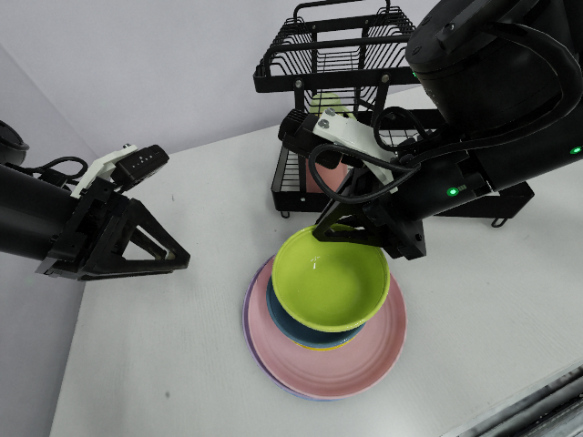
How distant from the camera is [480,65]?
4.04 inches

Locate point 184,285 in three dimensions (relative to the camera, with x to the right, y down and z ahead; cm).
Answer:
(-17.7, 11.1, 38.9)

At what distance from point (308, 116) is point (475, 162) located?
0.405ft

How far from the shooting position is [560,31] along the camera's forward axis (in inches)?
3.81

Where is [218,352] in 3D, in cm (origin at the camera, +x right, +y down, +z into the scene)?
(-10.0, 18.2, 32.0)

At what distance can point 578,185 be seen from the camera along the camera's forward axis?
17.58 inches

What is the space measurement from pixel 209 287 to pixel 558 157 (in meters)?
0.41

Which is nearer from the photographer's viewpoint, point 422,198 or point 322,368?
point 422,198

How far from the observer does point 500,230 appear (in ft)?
1.31

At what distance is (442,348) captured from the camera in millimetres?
299

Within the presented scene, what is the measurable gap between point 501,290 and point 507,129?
0.31 metres

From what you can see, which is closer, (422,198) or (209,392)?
(422,198)

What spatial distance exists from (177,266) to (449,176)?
0.24 m

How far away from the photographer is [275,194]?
0.41m

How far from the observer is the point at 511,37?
8.4cm

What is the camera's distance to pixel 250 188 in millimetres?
526

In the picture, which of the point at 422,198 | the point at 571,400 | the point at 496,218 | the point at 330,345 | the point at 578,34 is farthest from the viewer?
the point at 496,218
